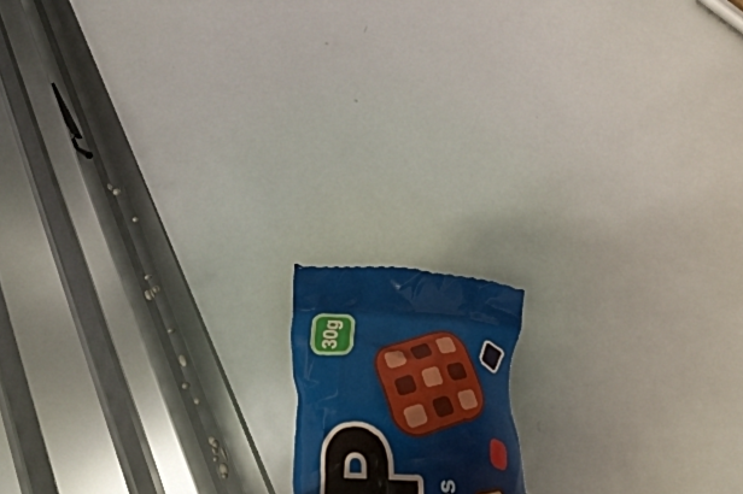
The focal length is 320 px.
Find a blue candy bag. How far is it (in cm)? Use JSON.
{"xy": [438, 394], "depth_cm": 7.5}
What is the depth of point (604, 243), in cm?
14.5
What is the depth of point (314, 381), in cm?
7.8
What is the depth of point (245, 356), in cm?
12.9
